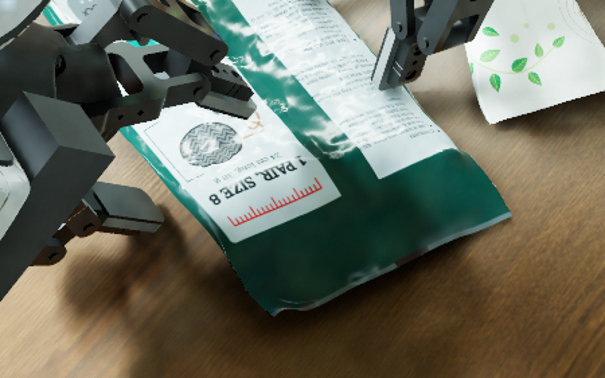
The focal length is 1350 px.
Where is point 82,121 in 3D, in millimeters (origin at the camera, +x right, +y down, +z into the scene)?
(-70, -22, 434)

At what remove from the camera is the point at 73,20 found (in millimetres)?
670

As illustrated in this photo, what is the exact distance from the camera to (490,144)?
0.650m

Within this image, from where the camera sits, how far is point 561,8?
67.5 cm

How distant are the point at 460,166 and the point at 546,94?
6.4 cm

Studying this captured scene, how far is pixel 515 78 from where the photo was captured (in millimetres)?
659

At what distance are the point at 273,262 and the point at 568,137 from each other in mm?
167

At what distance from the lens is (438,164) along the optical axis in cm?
62.4

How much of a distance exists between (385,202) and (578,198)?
96mm

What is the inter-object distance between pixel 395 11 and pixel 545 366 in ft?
0.561

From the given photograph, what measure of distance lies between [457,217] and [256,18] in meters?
0.147

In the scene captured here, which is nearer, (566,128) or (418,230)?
(418,230)

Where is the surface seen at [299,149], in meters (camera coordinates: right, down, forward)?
(-0.002, -0.018, 0.619)

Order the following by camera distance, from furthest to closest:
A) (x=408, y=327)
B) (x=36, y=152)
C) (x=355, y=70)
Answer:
(x=355, y=70)
(x=408, y=327)
(x=36, y=152)

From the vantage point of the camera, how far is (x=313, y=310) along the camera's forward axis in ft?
1.941

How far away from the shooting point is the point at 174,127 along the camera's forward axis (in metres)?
0.629

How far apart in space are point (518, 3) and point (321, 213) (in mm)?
161

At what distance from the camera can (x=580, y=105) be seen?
66.6 cm

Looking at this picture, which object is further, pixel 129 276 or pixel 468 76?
pixel 468 76

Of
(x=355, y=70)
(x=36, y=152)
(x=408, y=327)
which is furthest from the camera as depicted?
(x=355, y=70)

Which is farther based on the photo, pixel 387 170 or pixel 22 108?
pixel 387 170

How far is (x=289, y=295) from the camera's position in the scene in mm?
581

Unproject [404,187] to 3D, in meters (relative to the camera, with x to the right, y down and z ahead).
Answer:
(0.046, -0.001, 0.614)
